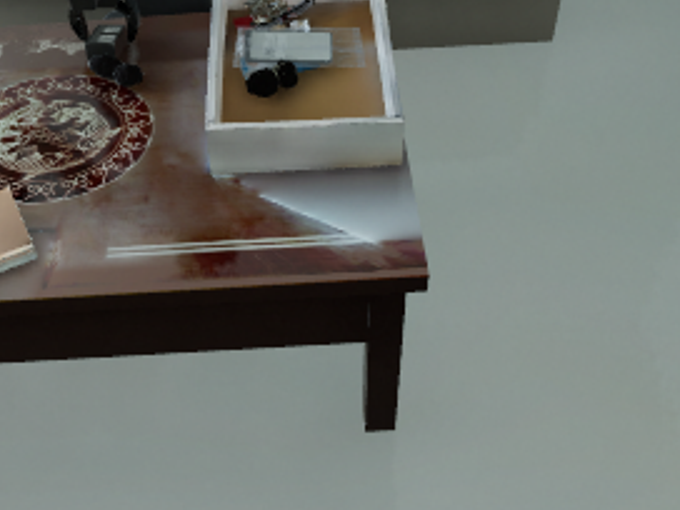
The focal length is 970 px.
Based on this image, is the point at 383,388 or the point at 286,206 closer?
the point at 286,206

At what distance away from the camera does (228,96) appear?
182.9cm

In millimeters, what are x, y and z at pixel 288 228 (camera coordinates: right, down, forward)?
(-86, -44, 1613)

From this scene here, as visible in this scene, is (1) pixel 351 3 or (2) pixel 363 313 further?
(1) pixel 351 3

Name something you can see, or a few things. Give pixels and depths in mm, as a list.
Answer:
- flat rectangular package (306, 48): 1859 mm
- white cardboard tray box (363, 123): 1627 mm

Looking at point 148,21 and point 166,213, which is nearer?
point 166,213

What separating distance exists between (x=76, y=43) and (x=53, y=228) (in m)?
0.515

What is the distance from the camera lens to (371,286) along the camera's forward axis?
1.559 meters

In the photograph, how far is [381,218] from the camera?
1627 mm

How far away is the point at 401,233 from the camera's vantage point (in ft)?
5.267

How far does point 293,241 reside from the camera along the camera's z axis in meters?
1.595

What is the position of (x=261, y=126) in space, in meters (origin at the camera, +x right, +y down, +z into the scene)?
(-0.132, -0.216, 1.620)

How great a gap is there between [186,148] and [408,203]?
41.7 cm

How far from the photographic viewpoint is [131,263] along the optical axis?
156.4 cm

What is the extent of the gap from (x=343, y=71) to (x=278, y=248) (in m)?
0.461

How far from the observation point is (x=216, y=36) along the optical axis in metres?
1.784

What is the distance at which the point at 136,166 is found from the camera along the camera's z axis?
1713mm

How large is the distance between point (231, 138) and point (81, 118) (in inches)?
13.78
